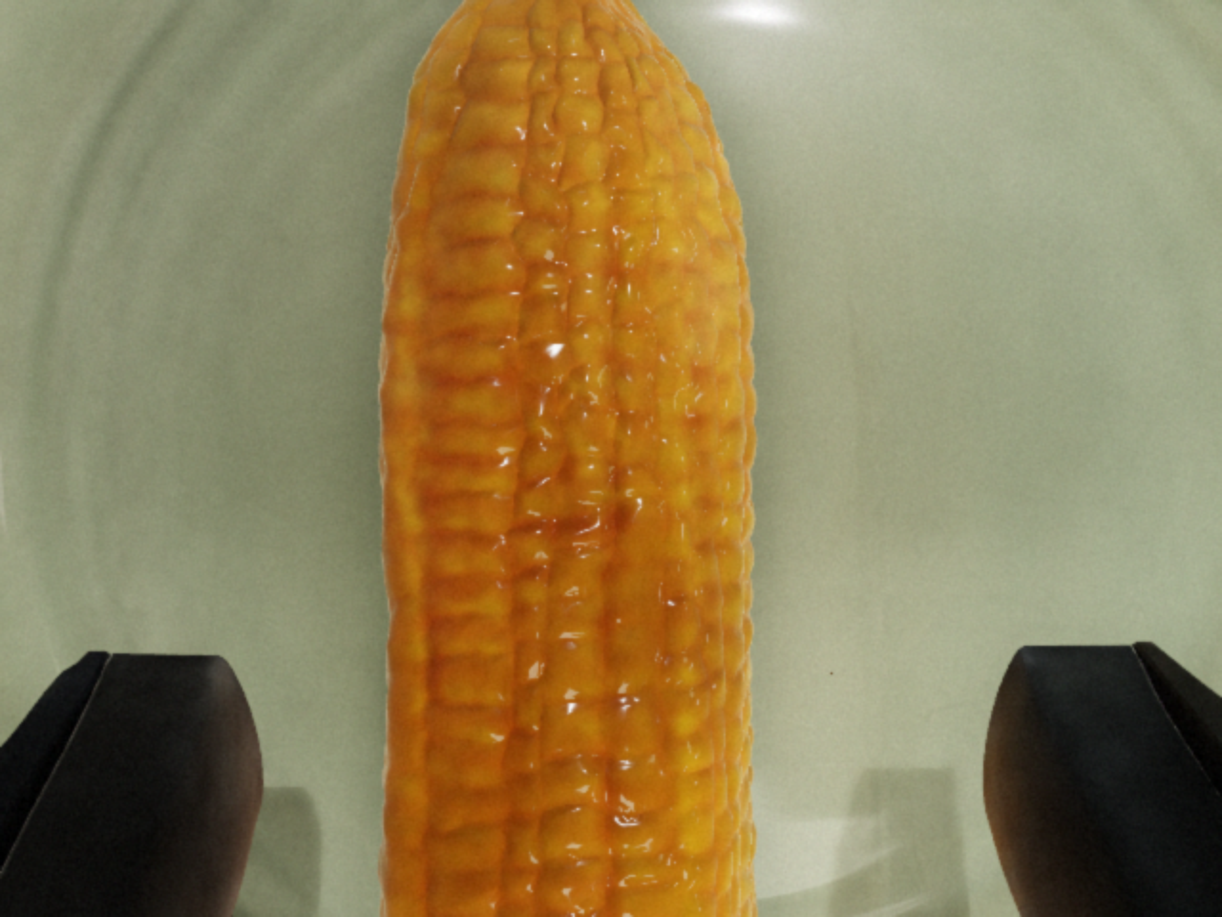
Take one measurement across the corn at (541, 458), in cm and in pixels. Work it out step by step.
True span ≈ 3.8 cm
Edge pixels: (380, 458), (754, 458)
Apparent span = 754 - 380 = 374 px
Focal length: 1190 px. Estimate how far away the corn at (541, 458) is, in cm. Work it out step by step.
Distance from the camera = focal length · true span / apparent span = 1190 · 3.8 / 374 = 12.1 cm
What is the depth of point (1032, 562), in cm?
14.8
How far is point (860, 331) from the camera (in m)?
0.147
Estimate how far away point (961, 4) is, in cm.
14.7
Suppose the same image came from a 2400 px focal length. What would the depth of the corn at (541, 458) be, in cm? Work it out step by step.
Distance from the camera = focal length · true span / apparent span = 2400 · 3.8 / 374 = 24.4 cm
